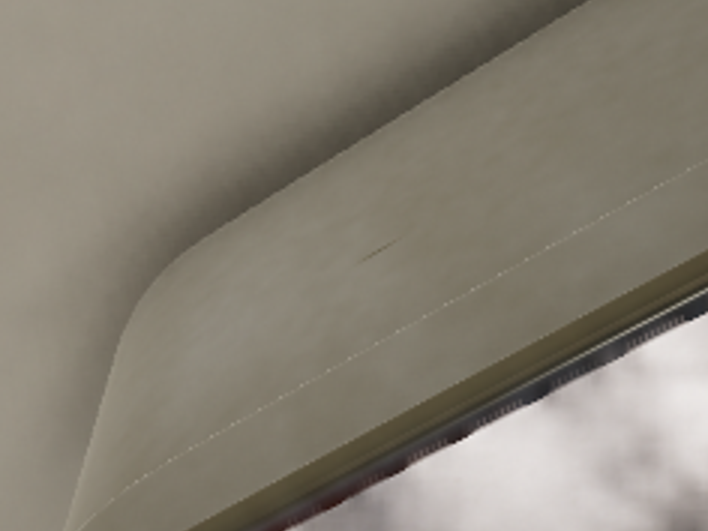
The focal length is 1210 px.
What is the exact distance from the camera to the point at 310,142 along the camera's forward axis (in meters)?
0.13

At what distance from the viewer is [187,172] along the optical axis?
0.13 meters

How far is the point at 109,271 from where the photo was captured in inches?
5.49

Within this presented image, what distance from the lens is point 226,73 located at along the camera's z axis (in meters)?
0.13

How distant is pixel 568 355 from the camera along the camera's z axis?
7.1 cm

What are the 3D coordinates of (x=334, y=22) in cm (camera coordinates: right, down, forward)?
(-0.2, -2.5, 12.7)

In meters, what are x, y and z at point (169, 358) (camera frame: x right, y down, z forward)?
(-0.017, 0.008, 0.110)

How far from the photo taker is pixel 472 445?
0.15 meters

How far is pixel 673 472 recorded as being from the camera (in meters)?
0.16

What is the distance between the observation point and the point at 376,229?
0.348 ft

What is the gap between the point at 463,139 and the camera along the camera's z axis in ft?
0.36
